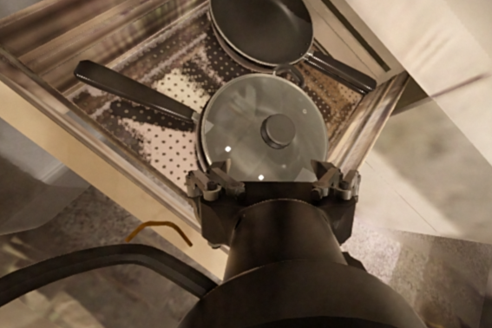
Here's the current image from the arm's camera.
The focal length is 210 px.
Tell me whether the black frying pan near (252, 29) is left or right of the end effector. left
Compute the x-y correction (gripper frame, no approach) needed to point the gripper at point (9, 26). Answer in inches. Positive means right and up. (-9.9, +5.3)
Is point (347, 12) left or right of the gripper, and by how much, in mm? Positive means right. +166
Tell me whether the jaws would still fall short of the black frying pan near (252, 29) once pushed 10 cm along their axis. Yep
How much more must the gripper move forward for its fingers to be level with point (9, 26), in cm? 0.9
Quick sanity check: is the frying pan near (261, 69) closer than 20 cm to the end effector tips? Nope
